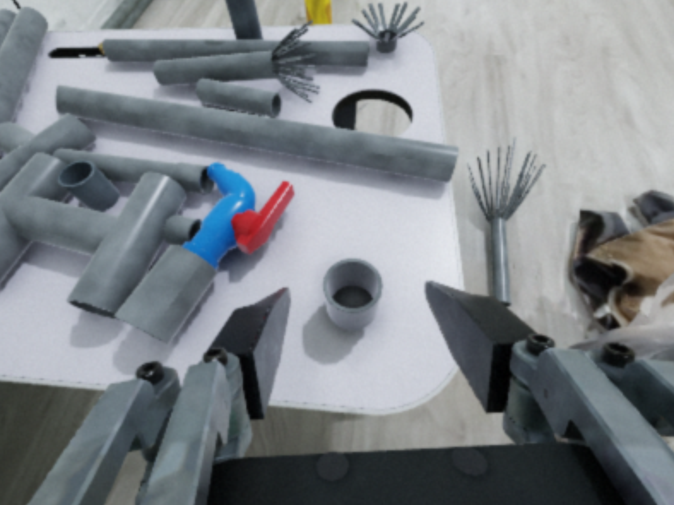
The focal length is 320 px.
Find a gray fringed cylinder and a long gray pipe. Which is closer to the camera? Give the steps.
Gray fringed cylinder: at (231, 72), depth ≈ 29.7 cm
Long gray pipe: at (407, 160), depth ≈ 23.4 cm
Compare the depths: 23.4 < 29.7
Closer to the camera: long gray pipe
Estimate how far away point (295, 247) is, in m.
0.229
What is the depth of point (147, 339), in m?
0.203
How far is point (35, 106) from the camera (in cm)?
32.8
